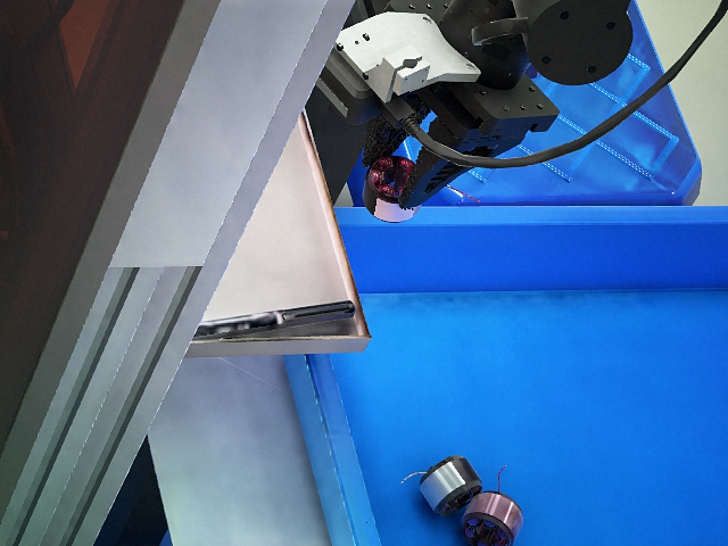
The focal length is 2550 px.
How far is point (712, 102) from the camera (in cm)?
294.7
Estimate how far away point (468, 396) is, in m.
1.681
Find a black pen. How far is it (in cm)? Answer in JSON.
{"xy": [289, 317], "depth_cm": 149.8}
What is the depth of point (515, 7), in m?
1.367
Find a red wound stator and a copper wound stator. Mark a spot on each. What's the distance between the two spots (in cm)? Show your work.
Red wound stator: at (502, 528), depth ≈ 158.5 cm
Copper wound stator: at (457, 474), depth ≈ 159.5 cm
Offset in the image plane ≈ 4.2 cm
Depth offset = 159.5 - 158.5 = 1.0 cm
Total distance = sqrt(offset in the image plane^2 + depth offset^2) = sqrt(4.2^2 + 1.0^2) = 4.3 cm
